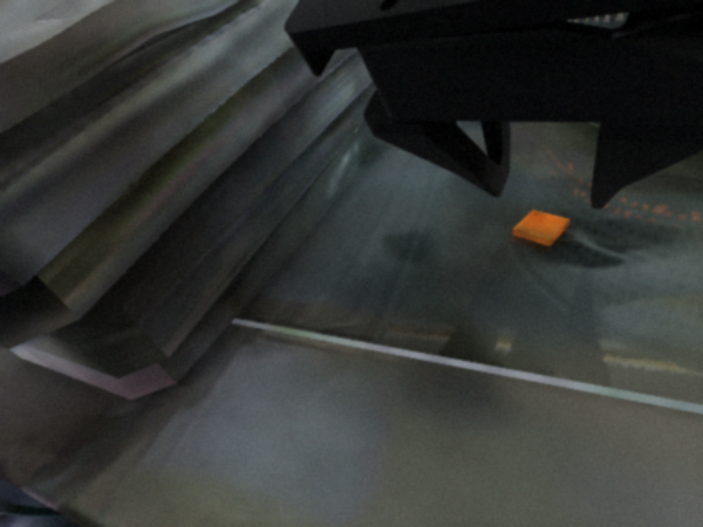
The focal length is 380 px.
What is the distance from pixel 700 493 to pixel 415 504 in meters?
0.066

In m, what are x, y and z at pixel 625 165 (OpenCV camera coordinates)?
(0.066, -0.023, 0.091)

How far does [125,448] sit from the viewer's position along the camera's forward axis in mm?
133

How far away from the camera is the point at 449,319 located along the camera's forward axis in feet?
0.455

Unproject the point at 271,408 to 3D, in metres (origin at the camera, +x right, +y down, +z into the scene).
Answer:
(-0.028, 0.050, 0.132)

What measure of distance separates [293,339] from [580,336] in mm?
102

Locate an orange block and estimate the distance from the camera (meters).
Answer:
[547,235], 0.155 meters

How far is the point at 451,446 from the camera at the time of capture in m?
0.108

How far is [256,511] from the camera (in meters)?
0.107

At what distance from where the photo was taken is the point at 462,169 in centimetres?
13.0

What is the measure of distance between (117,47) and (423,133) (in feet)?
0.256

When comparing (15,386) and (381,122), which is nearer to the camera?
(381,122)

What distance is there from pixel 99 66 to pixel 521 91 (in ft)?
0.308

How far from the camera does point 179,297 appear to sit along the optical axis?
13.0cm

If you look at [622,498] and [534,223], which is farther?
[534,223]

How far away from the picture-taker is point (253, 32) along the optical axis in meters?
0.129

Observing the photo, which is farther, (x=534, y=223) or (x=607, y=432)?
(x=534, y=223)

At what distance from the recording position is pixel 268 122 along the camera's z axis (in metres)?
0.151
